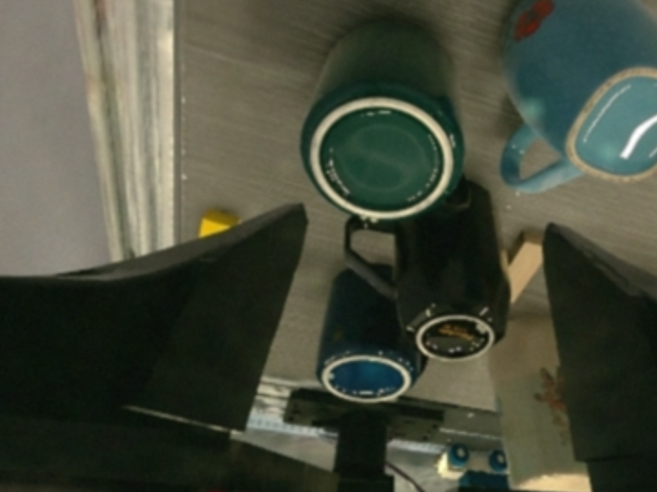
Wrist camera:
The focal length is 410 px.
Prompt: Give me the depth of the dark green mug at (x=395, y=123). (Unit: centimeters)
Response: 18.4 cm

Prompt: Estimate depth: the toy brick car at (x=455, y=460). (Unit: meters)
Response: 0.574 m

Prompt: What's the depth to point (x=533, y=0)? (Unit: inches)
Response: 7.3 in

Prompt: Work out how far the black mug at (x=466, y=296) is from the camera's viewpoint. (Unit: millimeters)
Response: 226 mm

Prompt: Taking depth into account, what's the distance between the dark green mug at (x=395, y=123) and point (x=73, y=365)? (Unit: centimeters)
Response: 15.0 cm

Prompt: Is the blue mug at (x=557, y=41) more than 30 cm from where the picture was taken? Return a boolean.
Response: false

